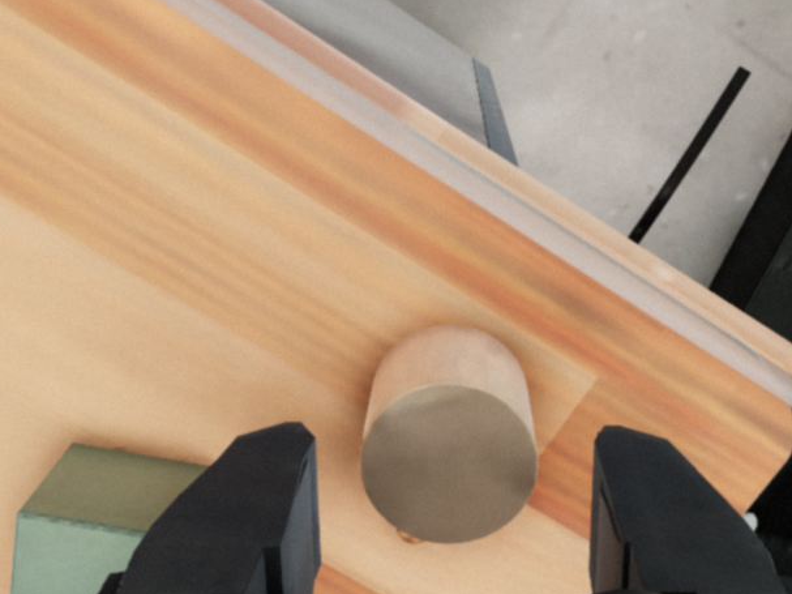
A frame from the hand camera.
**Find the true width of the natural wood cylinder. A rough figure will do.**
3 cm

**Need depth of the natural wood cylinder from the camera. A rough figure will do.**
18 cm

